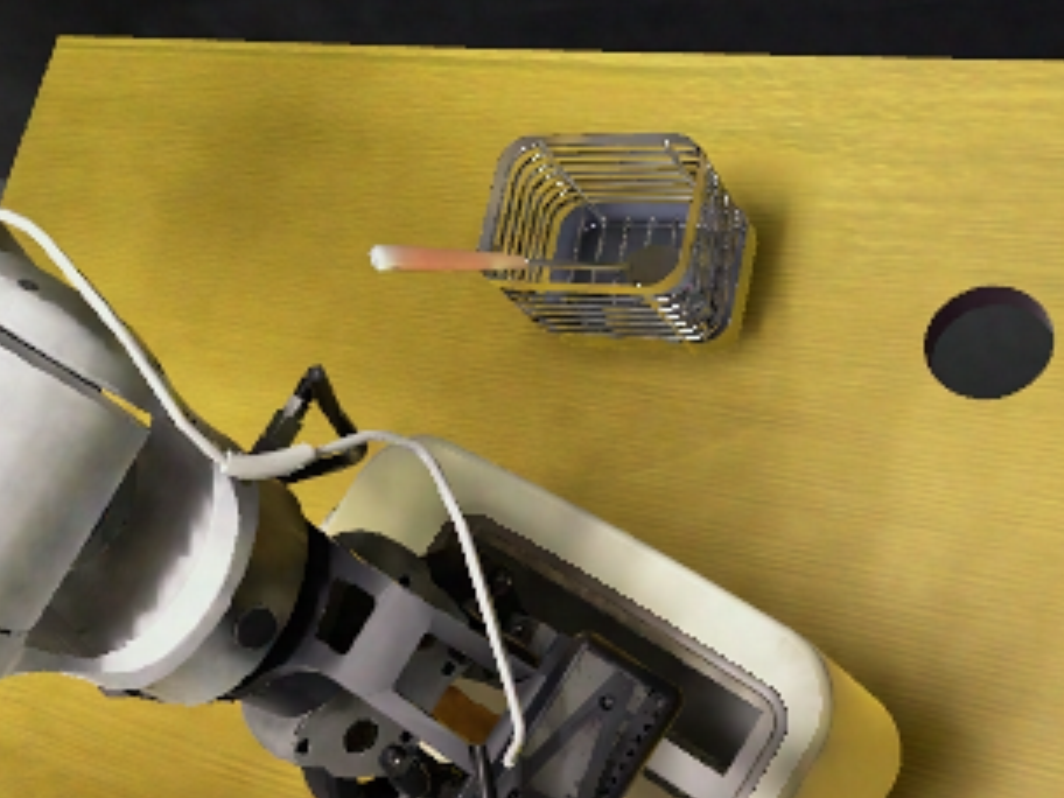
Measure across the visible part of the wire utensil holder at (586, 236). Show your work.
Actual span ≈ 13.9 cm
Edge pixels: (479, 243), (756, 243)
Span in the image = 756 - 479 = 277 px
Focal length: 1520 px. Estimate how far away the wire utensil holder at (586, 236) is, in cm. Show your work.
Depth = focal length · actual span / span in the image = 1520 · 13.9 / 277 = 76.3 cm
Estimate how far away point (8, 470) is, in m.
0.374
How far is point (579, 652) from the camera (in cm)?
40.4
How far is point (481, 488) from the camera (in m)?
0.617
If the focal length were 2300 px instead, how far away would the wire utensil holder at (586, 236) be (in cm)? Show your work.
Depth = focal length · actual span / span in the image = 2300 · 13.9 / 277 = 115.4 cm
